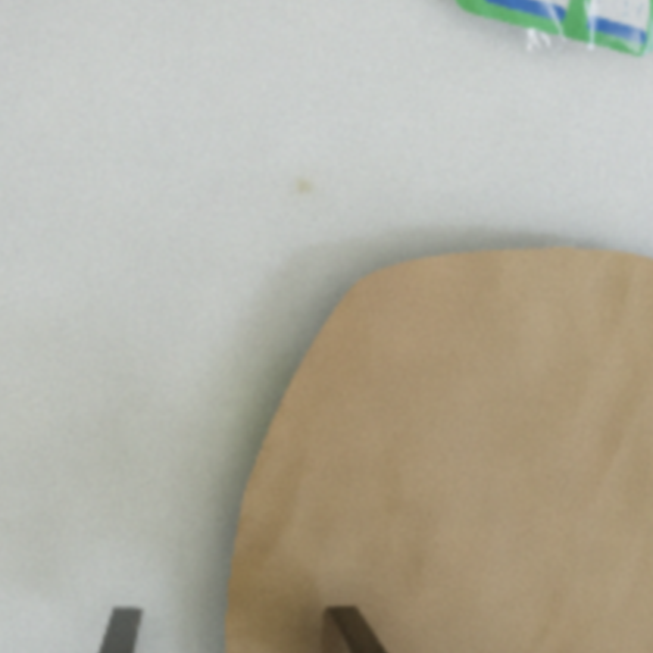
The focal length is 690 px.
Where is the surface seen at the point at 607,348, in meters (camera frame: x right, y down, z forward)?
(0.077, 0.004, 0.179)

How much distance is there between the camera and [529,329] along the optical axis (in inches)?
6.68

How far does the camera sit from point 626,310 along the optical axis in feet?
0.598

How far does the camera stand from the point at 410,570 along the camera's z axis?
15.5cm

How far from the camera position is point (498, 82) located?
0.620 ft

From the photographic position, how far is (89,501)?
0.161 meters

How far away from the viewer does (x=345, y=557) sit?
152 millimetres

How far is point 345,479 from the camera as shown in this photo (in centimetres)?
15.4

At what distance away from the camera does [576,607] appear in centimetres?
16.8

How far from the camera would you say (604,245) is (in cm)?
19.1
